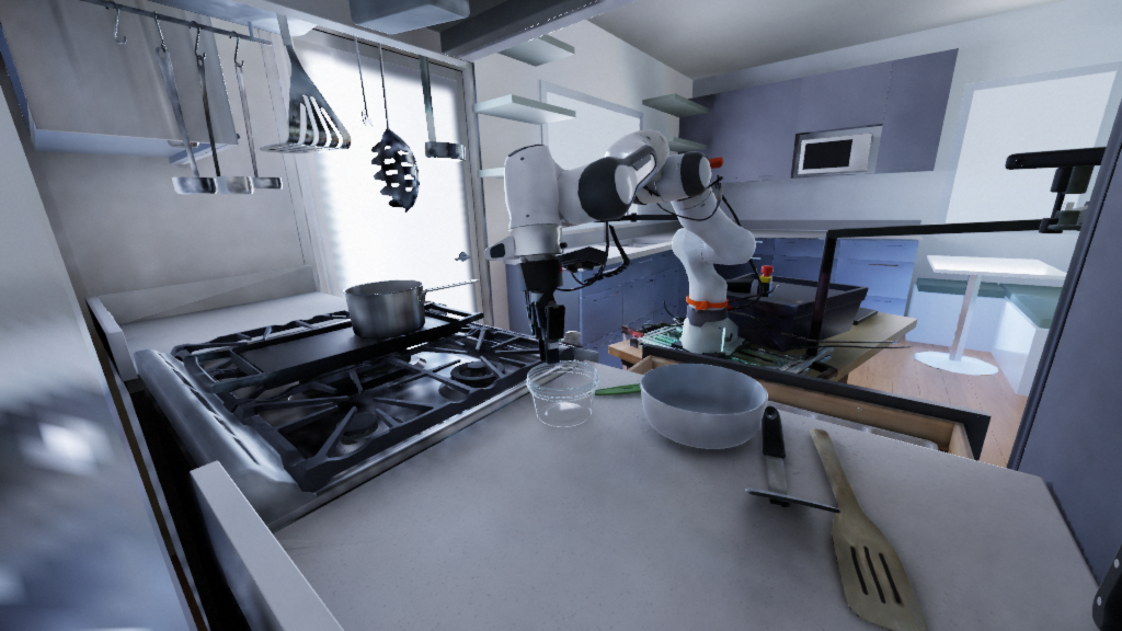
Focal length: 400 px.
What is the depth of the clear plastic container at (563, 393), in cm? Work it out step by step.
Actual span ~ 9.9 cm
Edges: (531, 393), (594, 393)
Span in pixels = 594 - 531 = 63 px
Depth = focal length * actual span / span in pixels = 400 * 9.9 / 63 = 62.9 cm
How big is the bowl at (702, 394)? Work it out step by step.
Actual span ~ 15.9 cm
Edges: (642, 398), (763, 413)
Span in pixels = sqrt((763 - 642)**2 + (413 - 398)**2) = 122 px
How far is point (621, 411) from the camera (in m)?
0.669
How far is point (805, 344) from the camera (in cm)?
131.0
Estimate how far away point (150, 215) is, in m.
1.348
